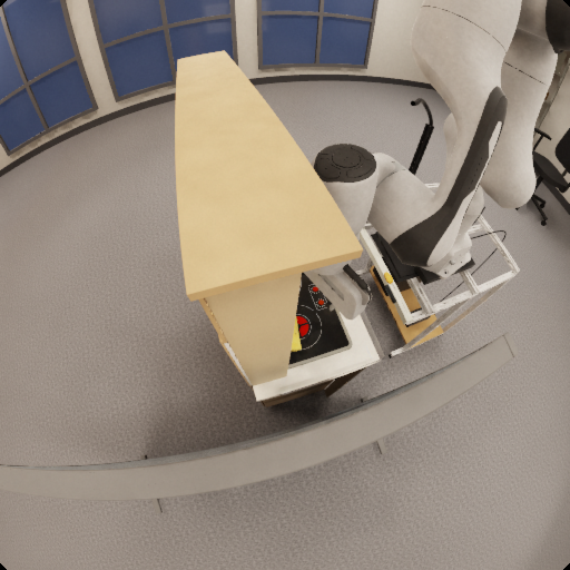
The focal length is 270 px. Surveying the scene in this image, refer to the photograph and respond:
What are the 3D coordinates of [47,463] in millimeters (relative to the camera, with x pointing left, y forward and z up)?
(1246, 827, -937)

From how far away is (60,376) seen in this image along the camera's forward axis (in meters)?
1.08

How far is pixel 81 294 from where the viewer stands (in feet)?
4.37

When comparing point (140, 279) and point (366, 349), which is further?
point (140, 279)

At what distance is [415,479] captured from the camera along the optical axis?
910mm

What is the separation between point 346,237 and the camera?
0.17 metres

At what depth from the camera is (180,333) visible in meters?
1.25

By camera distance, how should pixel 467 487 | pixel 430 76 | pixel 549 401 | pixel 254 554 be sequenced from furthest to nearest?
pixel 549 401
pixel 467 487
pixel 254 554
pixel 430 76

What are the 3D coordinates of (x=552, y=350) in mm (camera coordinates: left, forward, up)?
(-1802, 1181, -438)

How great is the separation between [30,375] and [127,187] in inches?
59.59

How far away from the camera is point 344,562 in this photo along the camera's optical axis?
719mm

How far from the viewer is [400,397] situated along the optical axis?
0.30 meters

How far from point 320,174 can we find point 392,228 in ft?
0.38

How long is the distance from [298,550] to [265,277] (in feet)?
4.14

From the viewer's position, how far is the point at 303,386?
536 mm

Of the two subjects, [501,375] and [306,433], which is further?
[501,375]

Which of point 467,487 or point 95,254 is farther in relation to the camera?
point 95,254

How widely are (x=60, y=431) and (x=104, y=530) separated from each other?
1.806ft

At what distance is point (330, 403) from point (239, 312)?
1.03 meters

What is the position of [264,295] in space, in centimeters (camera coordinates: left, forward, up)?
(1.6, 21.4, -0.8)

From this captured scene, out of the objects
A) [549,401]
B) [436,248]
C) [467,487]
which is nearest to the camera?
[436,248]

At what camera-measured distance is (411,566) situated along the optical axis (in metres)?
0.67

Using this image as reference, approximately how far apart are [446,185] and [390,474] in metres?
1.19
